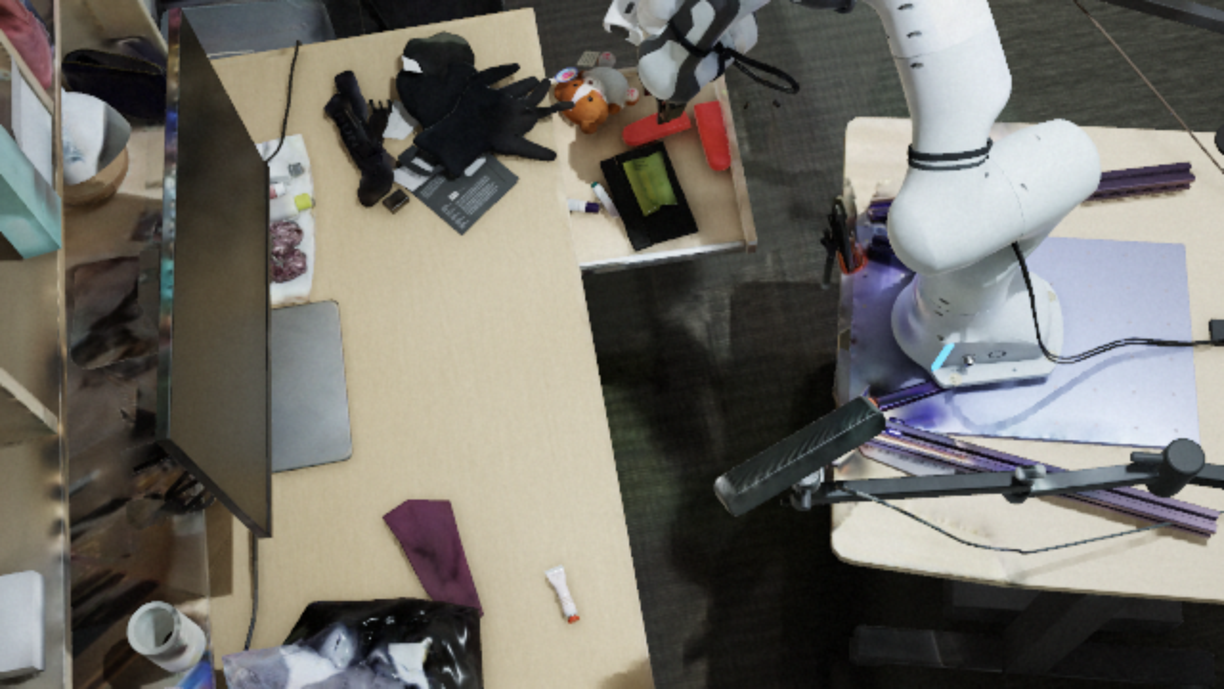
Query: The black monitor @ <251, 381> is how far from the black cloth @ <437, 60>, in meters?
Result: 0.66
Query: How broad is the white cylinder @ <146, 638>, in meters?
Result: 0.07
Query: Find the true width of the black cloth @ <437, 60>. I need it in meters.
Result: 0.10
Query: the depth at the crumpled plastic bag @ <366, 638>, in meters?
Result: 1.81
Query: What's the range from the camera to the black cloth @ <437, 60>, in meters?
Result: 2.15
